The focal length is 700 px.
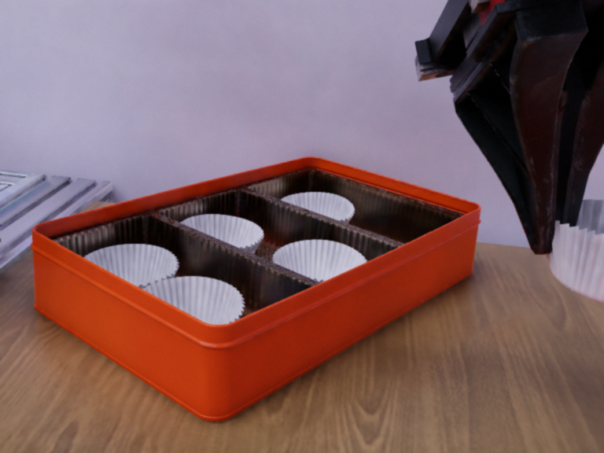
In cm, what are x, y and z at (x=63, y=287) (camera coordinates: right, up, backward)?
(-16.2, -4.1, -47.3)

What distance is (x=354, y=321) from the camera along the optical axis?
1.583ft

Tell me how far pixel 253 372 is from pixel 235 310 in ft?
0.242

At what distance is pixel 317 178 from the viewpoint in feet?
2.345

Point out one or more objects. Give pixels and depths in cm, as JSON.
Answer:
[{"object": "orange box", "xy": [142, 327], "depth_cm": 42.0}]

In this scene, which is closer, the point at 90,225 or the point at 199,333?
the point at 199,333

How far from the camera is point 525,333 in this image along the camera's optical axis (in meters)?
0.524

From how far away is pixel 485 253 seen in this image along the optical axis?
666mm

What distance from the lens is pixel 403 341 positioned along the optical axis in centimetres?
50.1

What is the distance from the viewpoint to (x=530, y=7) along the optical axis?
224 mm

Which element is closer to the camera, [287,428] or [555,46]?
[555,46]

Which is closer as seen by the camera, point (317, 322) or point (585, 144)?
point (585, 144)

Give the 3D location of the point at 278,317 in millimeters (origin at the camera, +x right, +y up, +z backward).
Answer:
(-14, -54, -413)

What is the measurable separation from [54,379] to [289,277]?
6.37 inches

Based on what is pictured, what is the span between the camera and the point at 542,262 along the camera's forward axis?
0.655 meters

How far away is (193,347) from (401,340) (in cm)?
17.3

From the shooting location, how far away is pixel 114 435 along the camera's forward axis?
384mm

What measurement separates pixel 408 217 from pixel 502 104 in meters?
0.356
